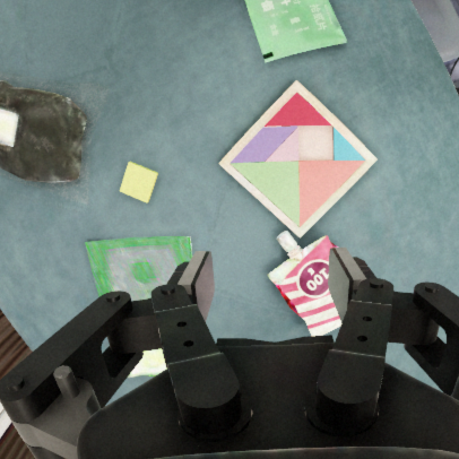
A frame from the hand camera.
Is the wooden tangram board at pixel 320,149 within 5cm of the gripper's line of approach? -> no
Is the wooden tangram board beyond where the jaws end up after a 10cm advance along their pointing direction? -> yes
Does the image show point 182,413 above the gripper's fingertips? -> no
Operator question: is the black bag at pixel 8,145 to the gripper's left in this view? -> yes
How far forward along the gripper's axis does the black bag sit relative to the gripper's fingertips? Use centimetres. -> 18.3cm
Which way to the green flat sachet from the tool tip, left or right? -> right
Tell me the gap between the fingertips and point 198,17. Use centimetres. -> 29.1cm
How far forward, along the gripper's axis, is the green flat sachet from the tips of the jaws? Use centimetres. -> 20.6cm
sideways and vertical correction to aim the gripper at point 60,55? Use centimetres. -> left by 23.8cm / up by 16.1cm
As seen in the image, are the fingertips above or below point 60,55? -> below
